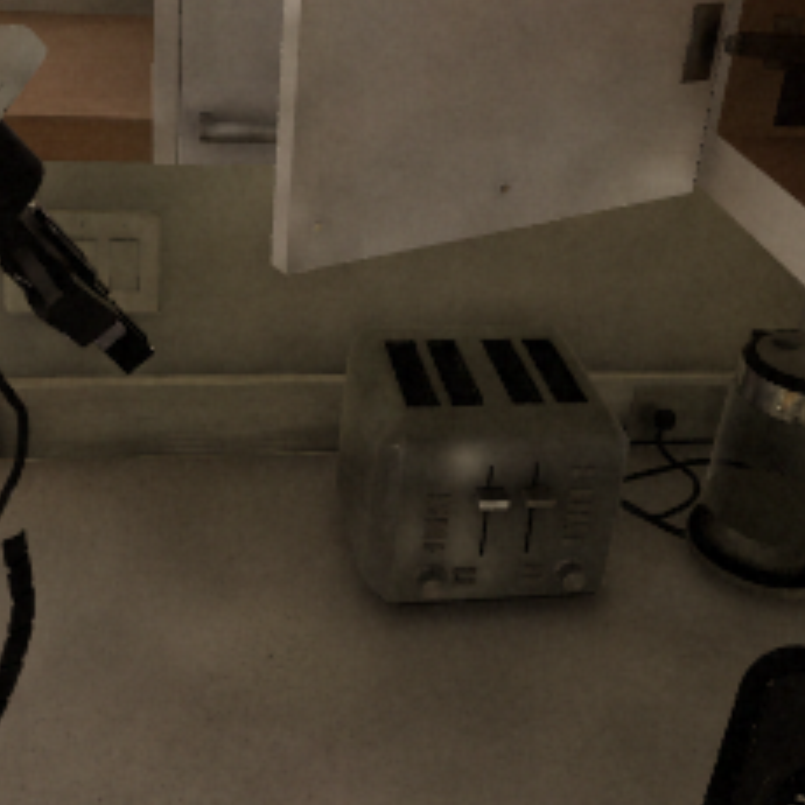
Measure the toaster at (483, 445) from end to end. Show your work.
Physical size ≈ 30.5 cm
Edges: (483, 325), (483, 602)
Size in pixels = 602 - 325 = 277 px
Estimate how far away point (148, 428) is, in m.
1.451
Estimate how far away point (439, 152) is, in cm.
84.3
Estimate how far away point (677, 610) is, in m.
1.287
